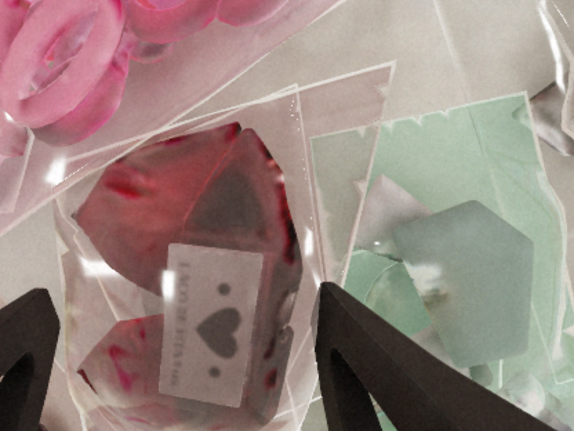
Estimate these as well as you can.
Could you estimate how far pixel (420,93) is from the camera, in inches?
5.7 inches from the camera.
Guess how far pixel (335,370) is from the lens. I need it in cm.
The depth is 7.7 centimetres.
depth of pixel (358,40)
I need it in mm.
Maybe 138 millimetres.
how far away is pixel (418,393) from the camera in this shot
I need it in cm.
Its depth is about 4.9 centimetres.
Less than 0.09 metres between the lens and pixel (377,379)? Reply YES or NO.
YES
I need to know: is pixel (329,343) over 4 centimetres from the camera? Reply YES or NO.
YES
